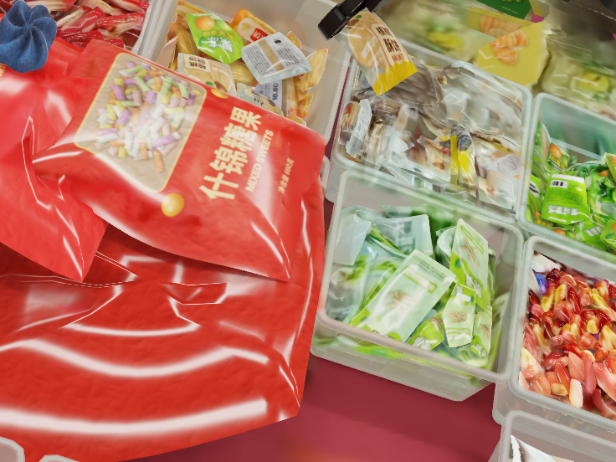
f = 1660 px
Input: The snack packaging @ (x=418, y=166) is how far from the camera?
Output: 2.48 m
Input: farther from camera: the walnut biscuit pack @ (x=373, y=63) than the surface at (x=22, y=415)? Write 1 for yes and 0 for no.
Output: 1
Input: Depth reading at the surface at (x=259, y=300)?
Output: 2.23 m
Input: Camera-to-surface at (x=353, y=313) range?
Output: 2.38 m
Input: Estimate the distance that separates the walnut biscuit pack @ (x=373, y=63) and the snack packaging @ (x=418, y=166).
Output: 0.17 m
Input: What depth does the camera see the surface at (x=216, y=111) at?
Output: 2.34 m
